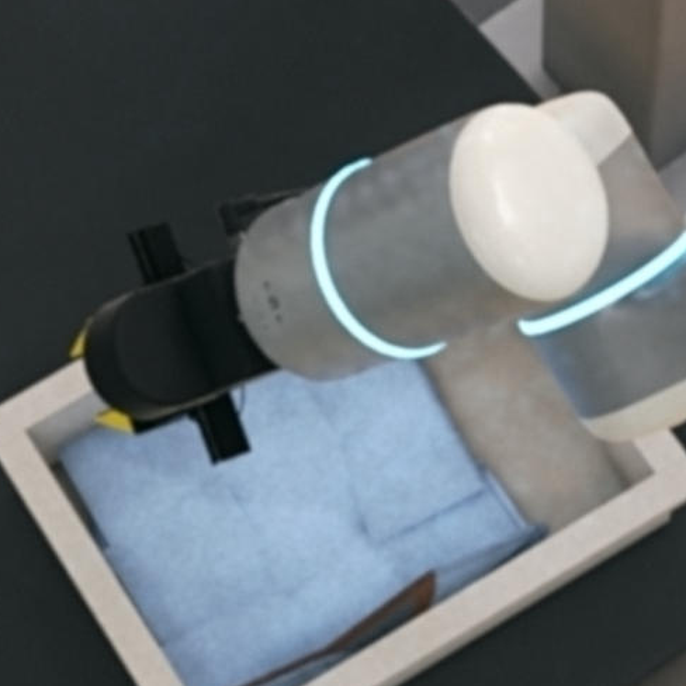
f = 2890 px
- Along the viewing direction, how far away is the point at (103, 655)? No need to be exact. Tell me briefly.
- Approximately 1.8 m.
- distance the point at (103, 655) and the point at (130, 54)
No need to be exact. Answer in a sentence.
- I'd say 0.4 m.
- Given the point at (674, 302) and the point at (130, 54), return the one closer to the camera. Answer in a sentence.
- Pretty sure it's the point at (674, 302).
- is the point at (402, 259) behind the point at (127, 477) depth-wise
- No
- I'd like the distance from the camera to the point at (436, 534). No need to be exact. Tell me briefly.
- Around 1.8 m.
